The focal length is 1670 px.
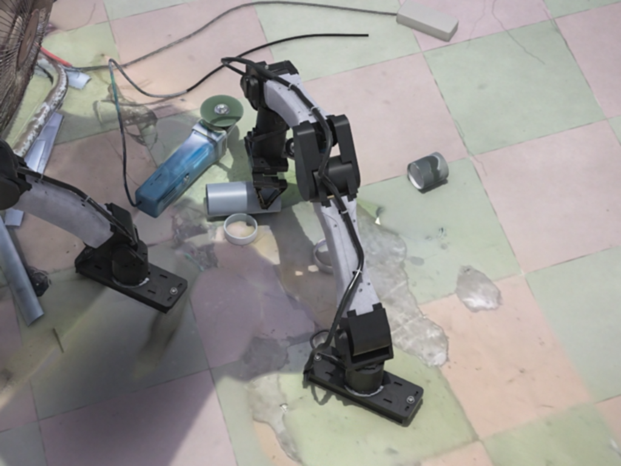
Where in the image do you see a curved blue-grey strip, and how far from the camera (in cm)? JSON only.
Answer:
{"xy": [17, 284], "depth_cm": 293.4}

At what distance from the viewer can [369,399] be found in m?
2.790

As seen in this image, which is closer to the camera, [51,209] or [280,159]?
[51,209]

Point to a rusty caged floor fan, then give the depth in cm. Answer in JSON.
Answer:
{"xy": [15, 43], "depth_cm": 296.2}

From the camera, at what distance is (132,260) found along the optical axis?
2852mm

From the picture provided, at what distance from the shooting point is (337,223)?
8.882 feet

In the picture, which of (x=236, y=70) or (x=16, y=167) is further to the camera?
(x=236, y=70)

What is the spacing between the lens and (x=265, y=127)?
2929 millimetres

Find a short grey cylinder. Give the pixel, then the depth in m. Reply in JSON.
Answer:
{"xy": [429, 173], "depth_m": 3.106}

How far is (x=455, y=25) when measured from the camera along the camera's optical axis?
133.82 inches

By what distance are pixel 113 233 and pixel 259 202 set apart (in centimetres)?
31.6

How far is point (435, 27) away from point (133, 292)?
90.5cm

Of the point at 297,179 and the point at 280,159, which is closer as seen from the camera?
the point at 297,179

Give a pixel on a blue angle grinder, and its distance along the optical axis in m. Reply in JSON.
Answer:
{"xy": [200, 156], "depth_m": 3.096}

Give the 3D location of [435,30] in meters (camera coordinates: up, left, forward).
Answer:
(0.412, -0.254, 3.397)

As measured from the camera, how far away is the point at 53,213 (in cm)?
274.4

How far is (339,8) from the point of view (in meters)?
3.452

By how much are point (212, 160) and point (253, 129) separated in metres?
0.201

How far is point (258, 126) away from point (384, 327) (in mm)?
455

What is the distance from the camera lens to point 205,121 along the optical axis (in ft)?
10.308

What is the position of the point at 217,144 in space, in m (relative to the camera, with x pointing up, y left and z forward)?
(0.166, 0.174, 3.118)
